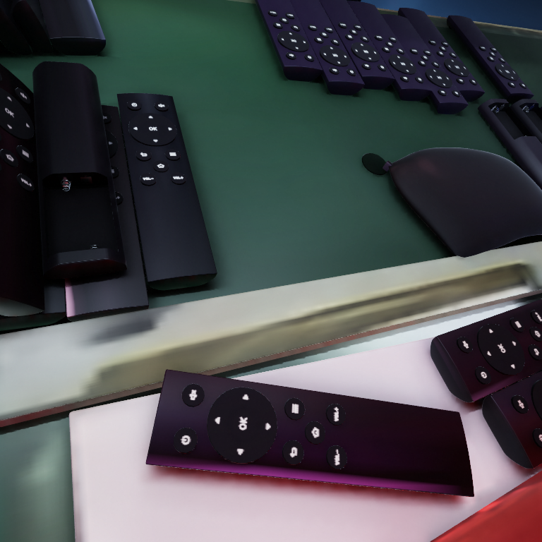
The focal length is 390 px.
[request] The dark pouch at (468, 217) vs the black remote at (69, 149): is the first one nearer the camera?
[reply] No.
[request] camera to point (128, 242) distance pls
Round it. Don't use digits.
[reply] Twenty-four centimetres.
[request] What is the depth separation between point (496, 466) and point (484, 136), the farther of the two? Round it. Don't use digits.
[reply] Twenty-one centimetres.
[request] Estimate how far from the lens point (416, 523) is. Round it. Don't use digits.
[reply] Twenty centimetres.
